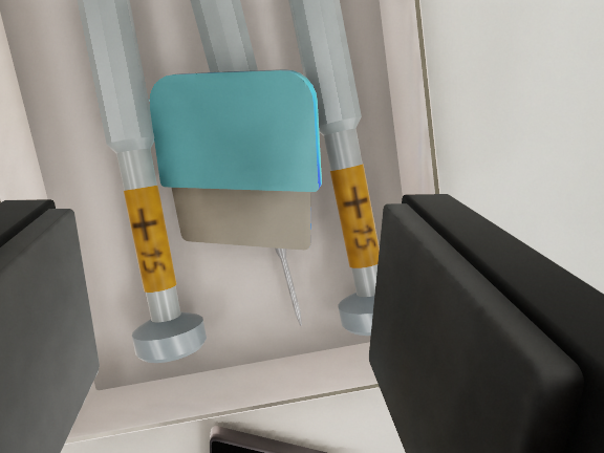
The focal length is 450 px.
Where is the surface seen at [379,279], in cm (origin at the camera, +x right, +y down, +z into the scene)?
(1.1, 0.8, 6.6)

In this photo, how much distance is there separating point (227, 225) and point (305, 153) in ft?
0.094

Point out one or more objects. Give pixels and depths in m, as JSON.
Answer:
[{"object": "screwdriver", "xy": [163, 329], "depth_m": 0.105}]

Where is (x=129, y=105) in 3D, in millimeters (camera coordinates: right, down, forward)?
(-39, -27, 99)

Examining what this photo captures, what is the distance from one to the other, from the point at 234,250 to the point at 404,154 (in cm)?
5.0

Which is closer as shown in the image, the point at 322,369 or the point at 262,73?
the point at 262,73

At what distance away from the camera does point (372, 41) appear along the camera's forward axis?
0.116 meters

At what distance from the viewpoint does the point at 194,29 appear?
110 millimetres

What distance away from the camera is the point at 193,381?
120 mm

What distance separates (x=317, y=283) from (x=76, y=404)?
0.075m

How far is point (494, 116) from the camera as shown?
0.408ft

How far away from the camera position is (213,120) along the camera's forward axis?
100mm

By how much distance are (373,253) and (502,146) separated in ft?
0.159

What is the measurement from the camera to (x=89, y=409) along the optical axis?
0.368 feet

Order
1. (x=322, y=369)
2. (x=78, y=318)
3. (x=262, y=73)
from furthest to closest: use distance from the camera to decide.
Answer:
(x=322, y=369), (x=262, y=73), (x=78, y=318)

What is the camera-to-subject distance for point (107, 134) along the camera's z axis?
101 millimetres

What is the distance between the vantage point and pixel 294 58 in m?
0.114

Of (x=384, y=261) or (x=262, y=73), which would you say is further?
(x=262, y=73)
